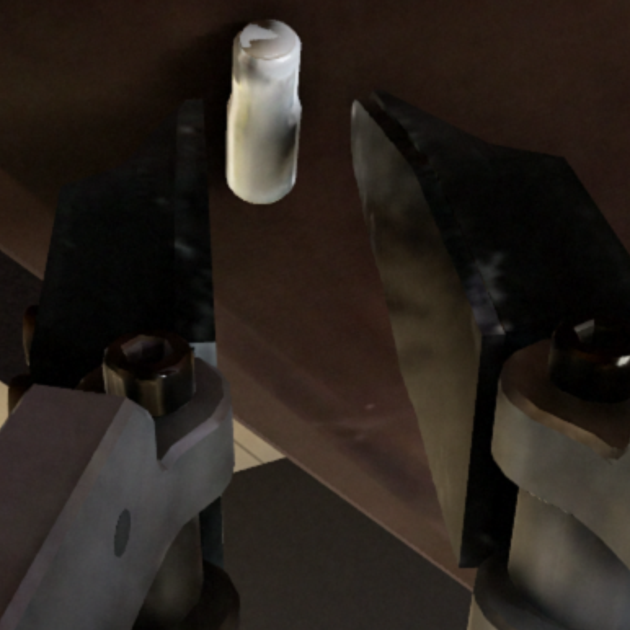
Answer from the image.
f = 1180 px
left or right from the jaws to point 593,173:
right
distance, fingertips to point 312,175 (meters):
0.018
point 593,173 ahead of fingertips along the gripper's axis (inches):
0.5
